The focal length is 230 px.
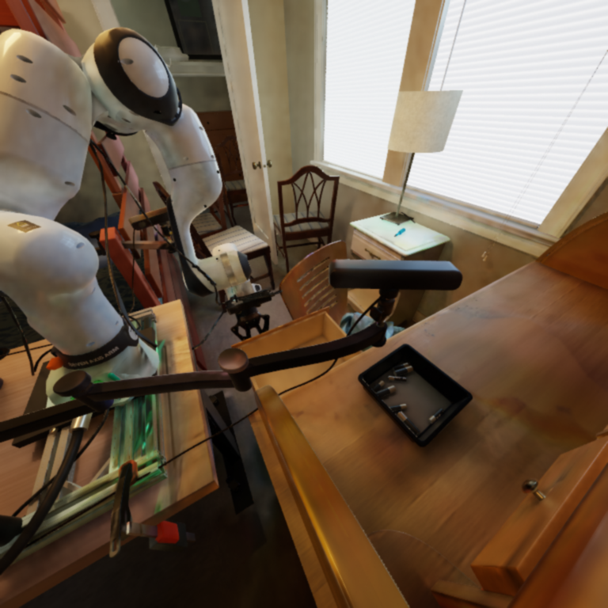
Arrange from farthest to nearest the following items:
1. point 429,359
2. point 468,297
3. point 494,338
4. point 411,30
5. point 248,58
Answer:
point 248,58 → point 411,30 → point 468,297 → point 494,338 → point 429,359

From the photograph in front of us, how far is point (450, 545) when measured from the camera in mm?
359

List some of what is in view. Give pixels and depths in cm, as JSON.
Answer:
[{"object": "lamp", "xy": [428, 127], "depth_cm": 104.8}, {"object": "dining chair", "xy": [310, 226], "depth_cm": 200.6}, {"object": "door", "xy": [257, 176], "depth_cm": 201.6}, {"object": "black tray", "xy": [419, 399], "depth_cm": 52.8}]

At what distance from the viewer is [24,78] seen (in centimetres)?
29.8

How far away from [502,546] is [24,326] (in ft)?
5.169

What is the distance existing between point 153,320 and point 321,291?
648 mm

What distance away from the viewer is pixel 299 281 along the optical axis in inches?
35.85

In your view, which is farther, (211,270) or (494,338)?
(494,338)

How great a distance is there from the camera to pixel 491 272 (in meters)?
1.190

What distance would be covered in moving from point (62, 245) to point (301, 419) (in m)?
0.500

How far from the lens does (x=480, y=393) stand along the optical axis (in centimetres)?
53.8

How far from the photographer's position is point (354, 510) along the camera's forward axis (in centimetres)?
39.2

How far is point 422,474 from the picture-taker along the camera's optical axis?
0.426 m

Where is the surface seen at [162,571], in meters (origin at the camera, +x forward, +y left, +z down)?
(0.861, 0.532, 1.009)

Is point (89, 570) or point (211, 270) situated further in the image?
point (89, 570)

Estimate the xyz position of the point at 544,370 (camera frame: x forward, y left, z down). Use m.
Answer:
(0.576, -0.606, 0.169)

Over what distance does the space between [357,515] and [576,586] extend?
37.4 centimetres

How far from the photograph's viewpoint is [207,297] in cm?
205.4
